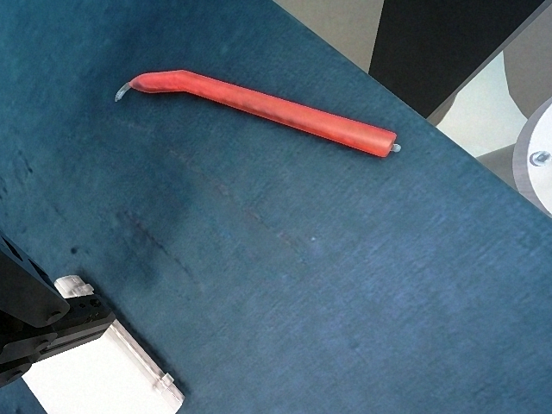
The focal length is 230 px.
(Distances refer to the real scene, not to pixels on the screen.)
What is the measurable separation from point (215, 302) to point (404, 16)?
1.251 feet

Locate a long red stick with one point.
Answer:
(194, 83)

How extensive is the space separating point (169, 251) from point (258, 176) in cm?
9.1

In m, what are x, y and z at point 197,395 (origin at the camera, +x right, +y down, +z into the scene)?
(-0.058, 0.140, 0.170)

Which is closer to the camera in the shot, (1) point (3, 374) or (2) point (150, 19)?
(1) point (3, 374)

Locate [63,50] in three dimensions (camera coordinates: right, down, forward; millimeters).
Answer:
(-190, -140, 205)

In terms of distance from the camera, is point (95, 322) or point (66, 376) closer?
point (95, 322)

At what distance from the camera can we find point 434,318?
0.423 ft

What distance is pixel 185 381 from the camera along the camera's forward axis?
6.80 inches

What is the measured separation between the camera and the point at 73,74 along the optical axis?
20.2cm

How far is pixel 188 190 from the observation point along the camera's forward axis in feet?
0.56

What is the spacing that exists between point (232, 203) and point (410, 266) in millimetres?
118

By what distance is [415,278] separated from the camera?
131mm

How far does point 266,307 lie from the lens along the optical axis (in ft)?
0.51

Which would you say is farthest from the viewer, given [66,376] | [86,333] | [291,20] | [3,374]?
[66,376]

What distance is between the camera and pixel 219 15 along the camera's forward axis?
0.537 feet

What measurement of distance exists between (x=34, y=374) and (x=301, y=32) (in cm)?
33.3

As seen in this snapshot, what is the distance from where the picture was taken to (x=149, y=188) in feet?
0.59
